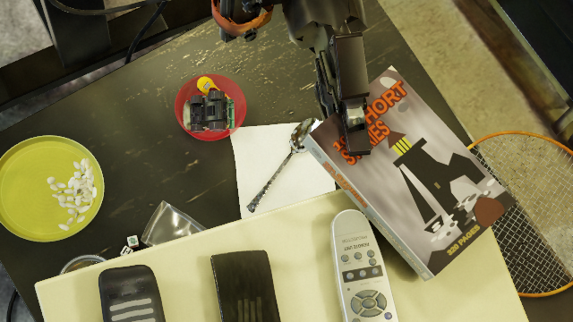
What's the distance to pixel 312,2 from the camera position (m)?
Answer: The photo places pixel 312,2 at a depth of 0.94 m.
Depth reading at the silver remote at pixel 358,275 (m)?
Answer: The silver remote at pixel 358,275 sits 0.91 m from the camera.
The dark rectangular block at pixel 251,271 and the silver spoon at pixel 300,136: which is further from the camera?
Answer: For the dark rectangular block at pixel 251,271 versus the silver spoon at pixel 300,136, the deeper object is the silver spoon.
